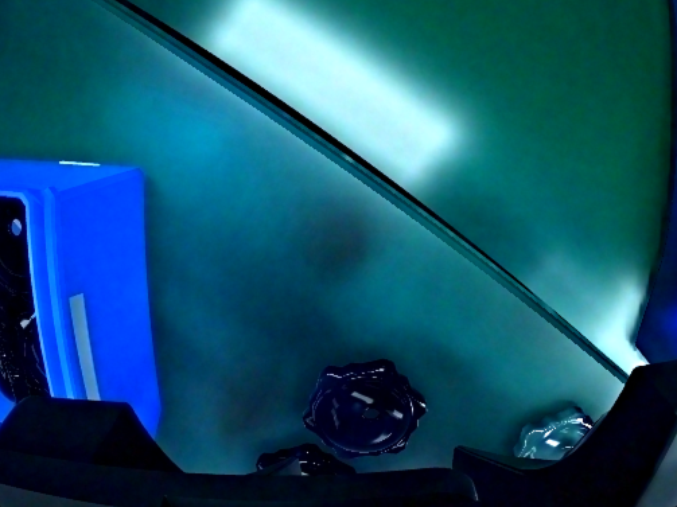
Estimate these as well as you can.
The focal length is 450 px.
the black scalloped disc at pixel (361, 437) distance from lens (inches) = 6.4
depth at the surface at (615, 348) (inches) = 7.5
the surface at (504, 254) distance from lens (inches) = 7.1
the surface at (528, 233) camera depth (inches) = 6.9
